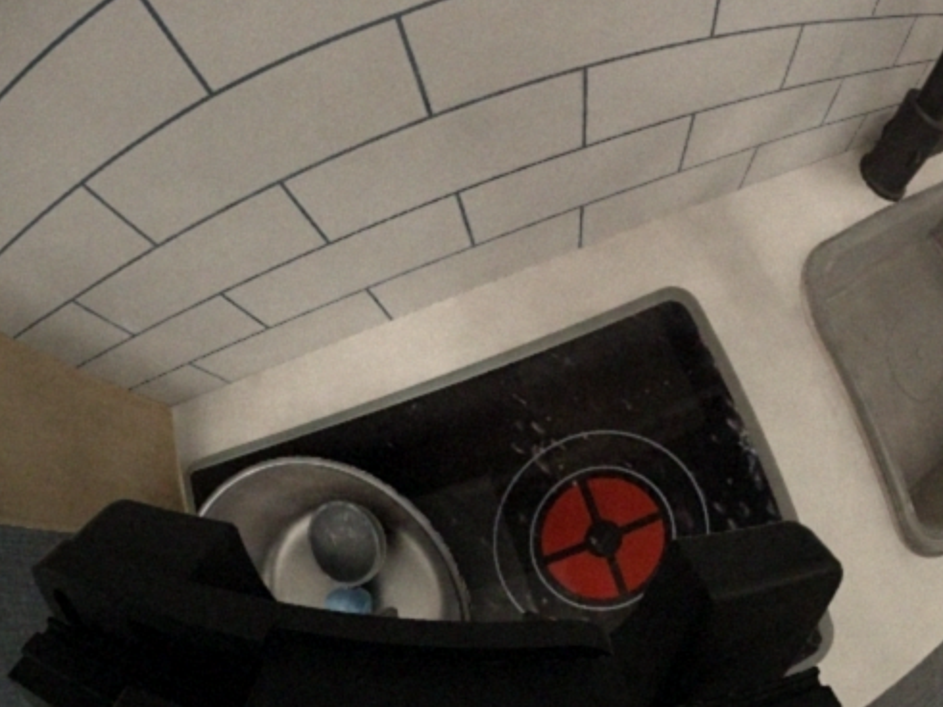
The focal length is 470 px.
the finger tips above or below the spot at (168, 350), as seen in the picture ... below
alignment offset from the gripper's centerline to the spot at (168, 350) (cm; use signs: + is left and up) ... [+14, +7]
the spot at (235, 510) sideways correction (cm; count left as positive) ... +9
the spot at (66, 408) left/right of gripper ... left
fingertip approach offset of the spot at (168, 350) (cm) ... 7
